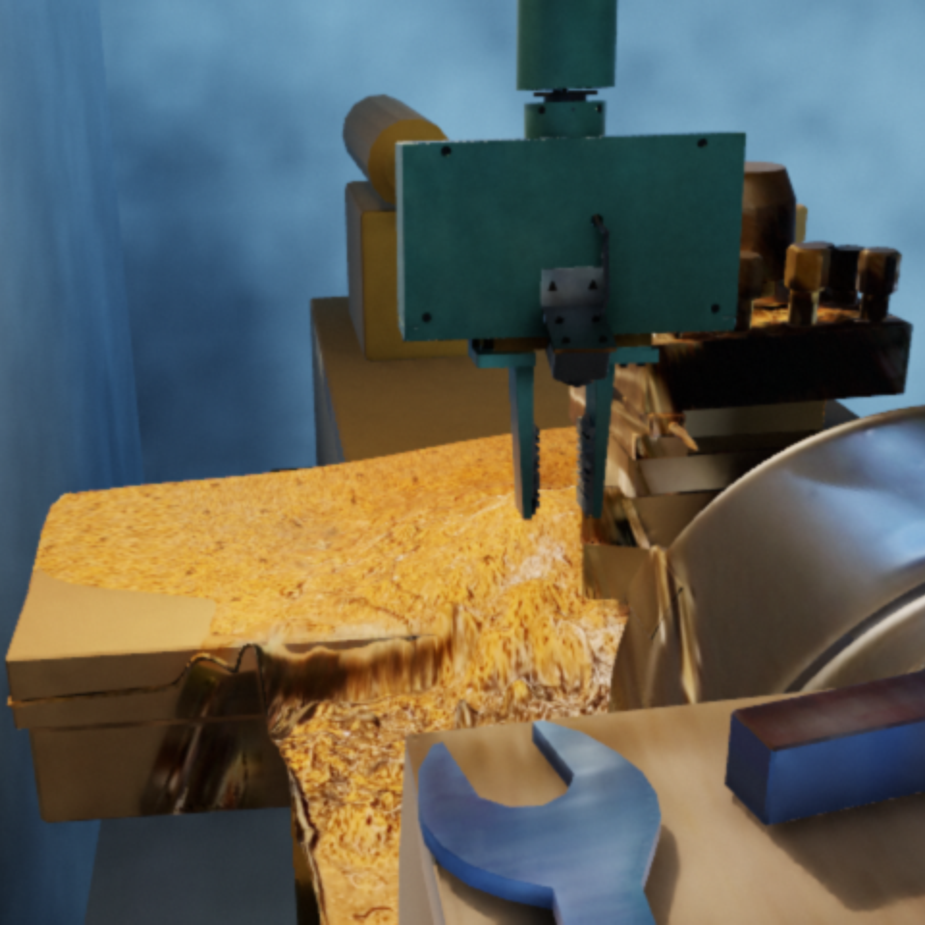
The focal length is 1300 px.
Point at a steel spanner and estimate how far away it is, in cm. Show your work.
Position in the image: (602, 833)
Edges: (418, 822), (660, 822)
Span in pixels = 660 − 418 = 242 px
True span ≈ 4.2 cm
Depth = focal length × true span ÷ span in pixels = 1300 × 4.2 ÷ 242 = 22.6 cm
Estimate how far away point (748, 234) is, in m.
0.770
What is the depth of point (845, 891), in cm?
21.5
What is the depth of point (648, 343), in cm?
59.2
